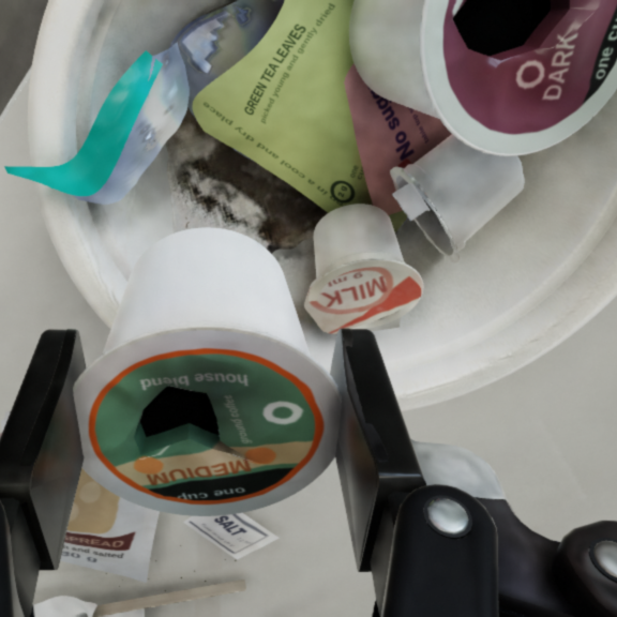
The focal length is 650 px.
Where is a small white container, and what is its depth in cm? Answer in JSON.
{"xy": [461, 183], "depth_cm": 16.6}
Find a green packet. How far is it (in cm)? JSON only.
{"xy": [286, 55], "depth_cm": 15.6}
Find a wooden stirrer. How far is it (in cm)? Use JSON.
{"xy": [157, 599], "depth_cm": 32.6}
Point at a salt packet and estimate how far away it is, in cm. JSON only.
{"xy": [239, 526], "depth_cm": 30.1}
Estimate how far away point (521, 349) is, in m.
0.179
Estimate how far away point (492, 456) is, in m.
0.283
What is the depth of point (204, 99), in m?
0.156
